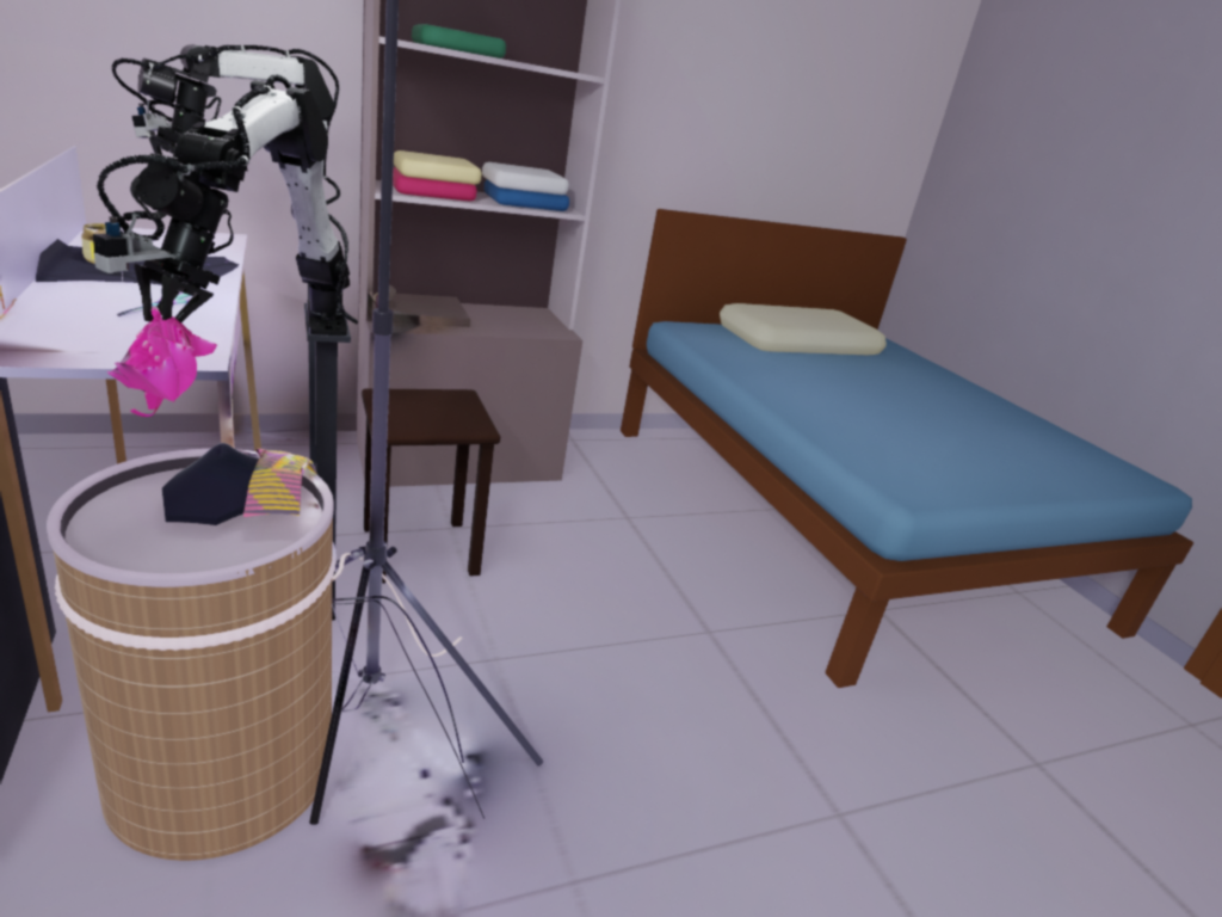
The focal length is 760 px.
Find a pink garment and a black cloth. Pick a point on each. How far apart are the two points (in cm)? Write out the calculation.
Pink garment: at (170, 342), depth ≈ 106.9 cm
Black cloth: at (205, 494), depth ≈ 120.1 cm
Offset in the image plane ≈ 22.1 cm
Depth offset = 120.1 − 106.9 = 13.2 cm
Distance = √(offset in the image plane² + depth offset²) = √(22.1² + 13.2²) = 25.7 cm
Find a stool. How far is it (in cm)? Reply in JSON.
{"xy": [456, 419], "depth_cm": 201.7}
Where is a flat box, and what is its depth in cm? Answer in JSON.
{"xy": [426, 303], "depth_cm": 251.3}
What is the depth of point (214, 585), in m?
1.080
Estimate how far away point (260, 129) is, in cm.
117.1
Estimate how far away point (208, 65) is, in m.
1.632
